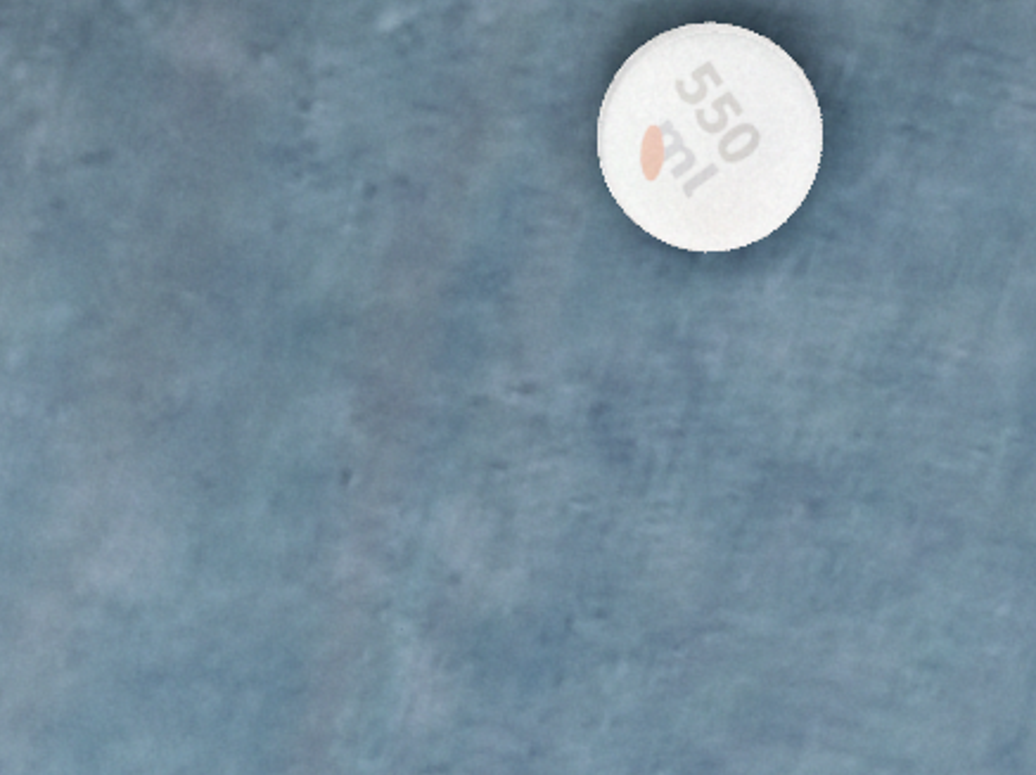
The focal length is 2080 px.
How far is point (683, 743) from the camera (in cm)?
33.6
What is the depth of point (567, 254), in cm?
31.5
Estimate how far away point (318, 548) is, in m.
0.328
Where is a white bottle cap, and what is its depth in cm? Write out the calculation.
Position in the image: (724, 95)
Edge pixels: (710, 23), (710, 250)
Size in pixels = 250 - 23 = 227 px
True size ≈ 3.2 cm
Depth = focal length · true size / size in pixels = 2080 · 3.2 / 227 = 29.3 cm
